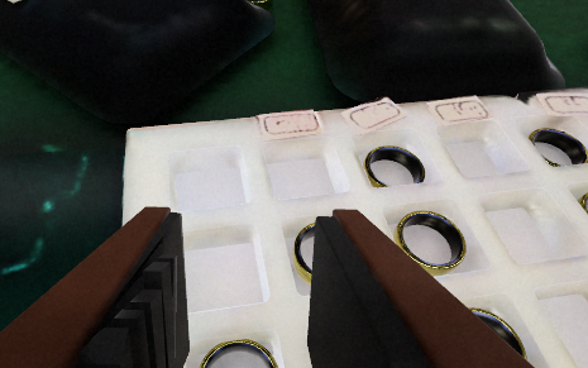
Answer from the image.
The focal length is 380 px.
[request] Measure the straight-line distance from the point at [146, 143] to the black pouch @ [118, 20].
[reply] 7.2 centimetres
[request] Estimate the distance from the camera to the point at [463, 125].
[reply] 16.7 centimetres
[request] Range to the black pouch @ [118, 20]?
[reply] 17.2 centimetres
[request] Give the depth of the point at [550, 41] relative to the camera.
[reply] 25.1 centimetres
